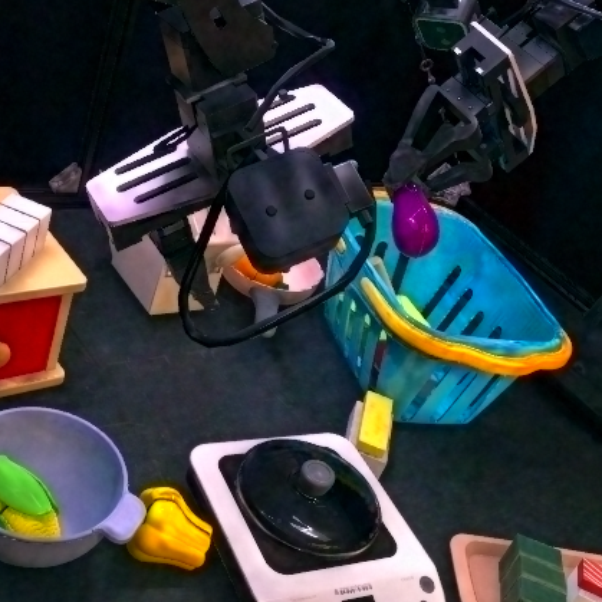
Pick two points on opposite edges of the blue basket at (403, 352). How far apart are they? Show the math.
True span ≈ 19.7 cm
Edges: (352, 371), (499, 252)
Span in the image = sqrt((499 - 352)^2 + (371 - 252)^2) = 189 px
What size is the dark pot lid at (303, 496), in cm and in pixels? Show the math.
True span ≈ 11.6 cm
Edges: (238, 464), (377, 534)
Span in the image = sqrt((377 - 238)^2 + (534 - 464)^2) = 156 px
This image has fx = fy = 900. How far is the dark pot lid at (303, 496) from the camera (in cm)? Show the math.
Distance from the camera = focal length * true span / span in the image = 900 * 11.6 / 156 = 66.9 cm
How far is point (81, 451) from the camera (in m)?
0.67
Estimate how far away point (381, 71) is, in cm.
116.8
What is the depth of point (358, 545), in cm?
65.6
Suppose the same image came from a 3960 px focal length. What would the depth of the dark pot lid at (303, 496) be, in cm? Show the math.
Distance from the camera = focal length * true span / span in the image = 3960 * 11.6 / 156 = 294.5 cm
